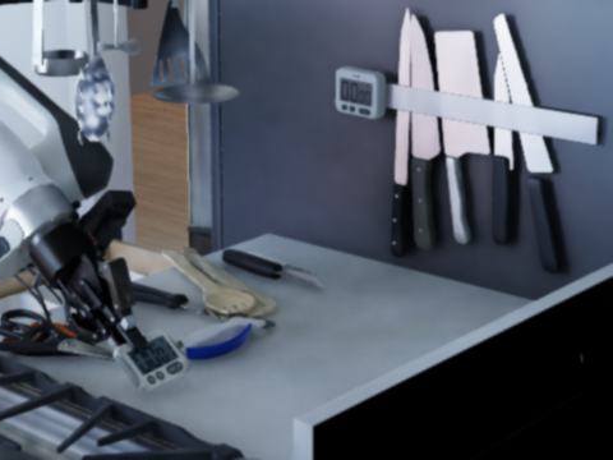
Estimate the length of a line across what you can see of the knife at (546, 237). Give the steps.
Actual size: about 13.4 cm
Opposite edges: (535, 176), (553, 274)
Size in pixels = sqrt((553 - 535)^2 + (274 - 176)^2) = 100 px
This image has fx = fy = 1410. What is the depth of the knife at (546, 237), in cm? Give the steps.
Depth = focal length * actual size / size in pixels = 1410 * 13.4 / 100 = 188.9 cm
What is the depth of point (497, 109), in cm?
188.4
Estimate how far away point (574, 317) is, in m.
1.665
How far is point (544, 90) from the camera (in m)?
1.842
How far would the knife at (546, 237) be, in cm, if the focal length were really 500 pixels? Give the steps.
Depth = focal length * actual size / size in pixels = 500 * 13.4 / 100 = 67.0 cm
